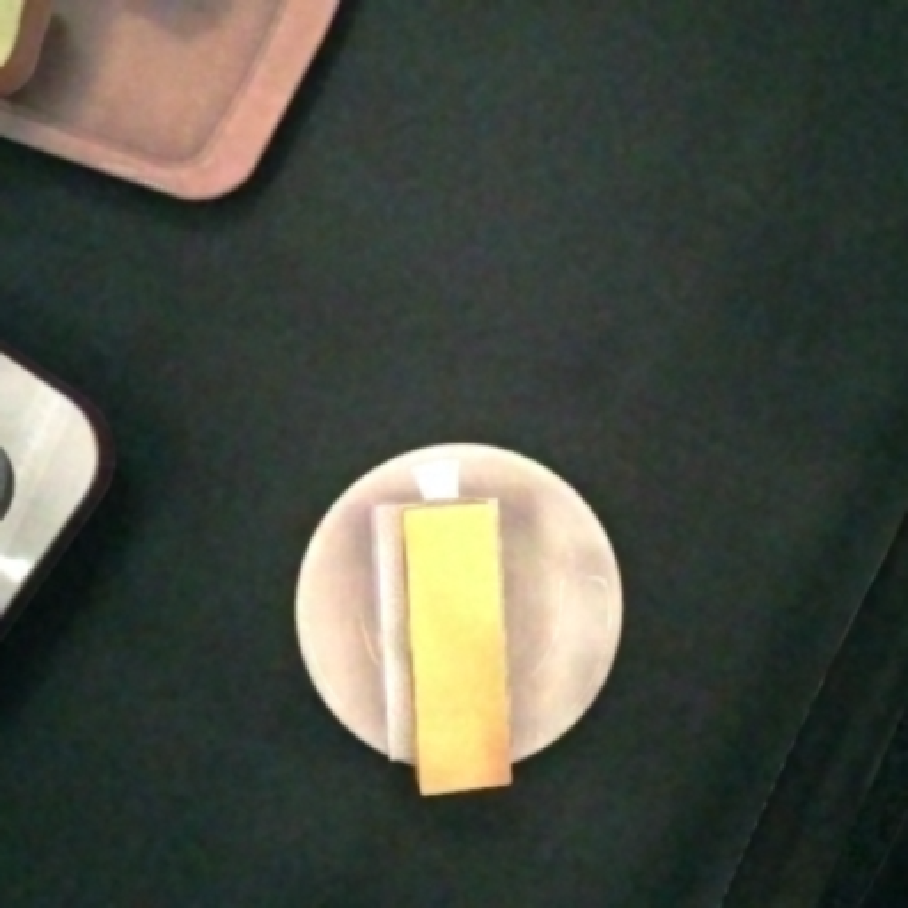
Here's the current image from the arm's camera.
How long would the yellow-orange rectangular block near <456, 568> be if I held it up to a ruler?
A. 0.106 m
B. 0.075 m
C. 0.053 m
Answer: B
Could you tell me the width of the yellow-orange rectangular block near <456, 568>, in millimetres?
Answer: 25 mm
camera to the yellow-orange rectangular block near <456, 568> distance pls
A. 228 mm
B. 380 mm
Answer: A
